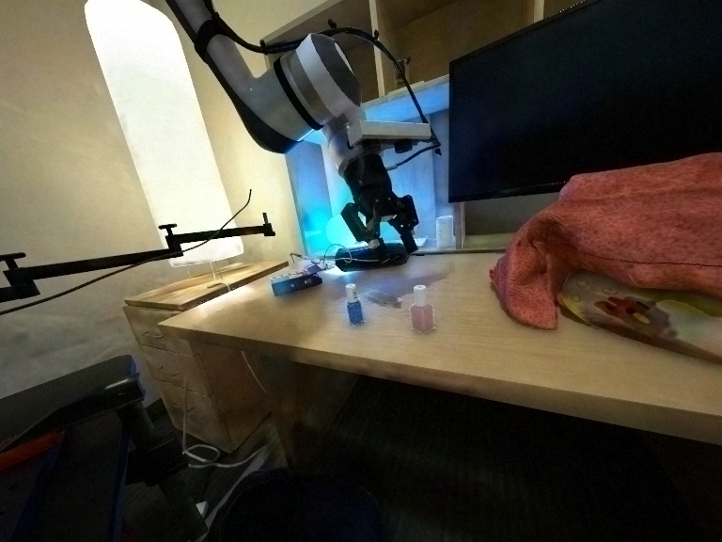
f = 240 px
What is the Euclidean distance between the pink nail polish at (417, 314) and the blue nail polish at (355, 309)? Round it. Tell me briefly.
Just about 0.10 metres.
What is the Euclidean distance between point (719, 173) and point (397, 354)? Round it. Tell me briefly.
Just about 0.38 metres.
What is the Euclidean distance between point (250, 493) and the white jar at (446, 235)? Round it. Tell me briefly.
Just about 0.96 metres.
